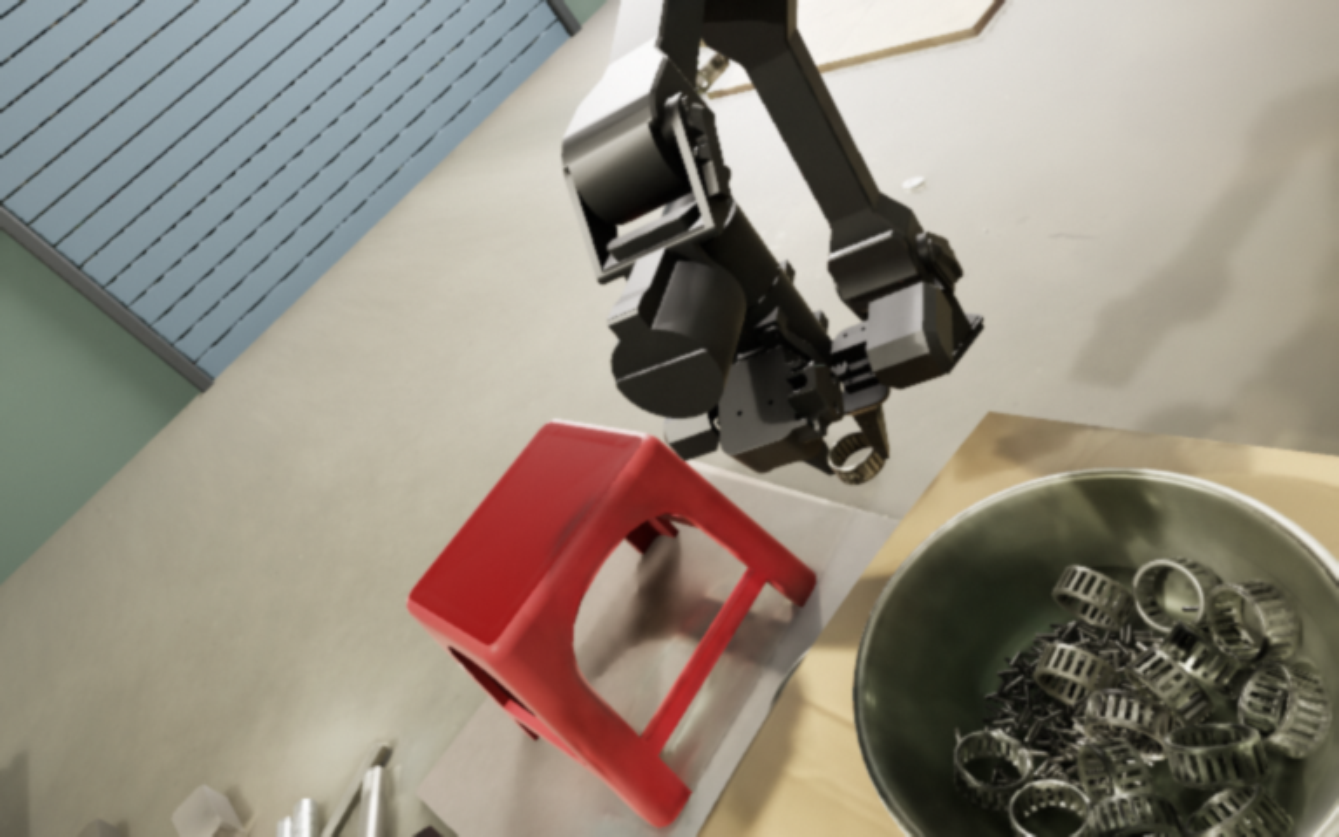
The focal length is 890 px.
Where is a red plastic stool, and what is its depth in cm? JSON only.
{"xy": [537, 541], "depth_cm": 84.0}
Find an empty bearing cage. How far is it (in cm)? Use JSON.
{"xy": [1071, 579], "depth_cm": 44.1}
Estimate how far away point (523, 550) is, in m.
0.844
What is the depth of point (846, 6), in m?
2.125
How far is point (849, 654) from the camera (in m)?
0.535
